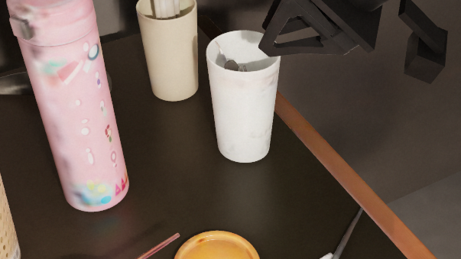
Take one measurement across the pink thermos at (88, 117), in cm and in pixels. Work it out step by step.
Actual span ≈ 6.1 cm
Edge pixels: (44, 126), (113, 112)
Span in pixels = √((113 - 44)² + (126 - 112)²) = 70 px
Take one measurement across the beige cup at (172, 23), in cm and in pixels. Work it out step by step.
Actual span ≈ 6.3 cm
Edge pixels: (139, 24), (197, 23)
Span in pixels = √((197 - 139)² + (24 - 23)²) = 58 px
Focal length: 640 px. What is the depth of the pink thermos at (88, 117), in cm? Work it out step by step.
Distance = focal length × actual span / span in pixels = 640 × 6.1 / 70 = 55.8 cm
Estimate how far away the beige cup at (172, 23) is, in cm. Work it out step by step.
Distance = focal length × actual span / span in pixels = 640 × 6.3 / 58 = 69.5 cm
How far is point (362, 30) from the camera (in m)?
0.457
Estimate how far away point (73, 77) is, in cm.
51.7
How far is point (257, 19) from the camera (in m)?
1.075
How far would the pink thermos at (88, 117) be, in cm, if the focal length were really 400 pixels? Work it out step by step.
Distance = focal length × actual span / span in pixels = 400 × 6.1 / 70 = 34.9 cm
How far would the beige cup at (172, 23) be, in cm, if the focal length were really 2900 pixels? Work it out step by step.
Distance = focal length × actual span / span in pixels = 2900 × 6.3 / 58 = 315.0 cm
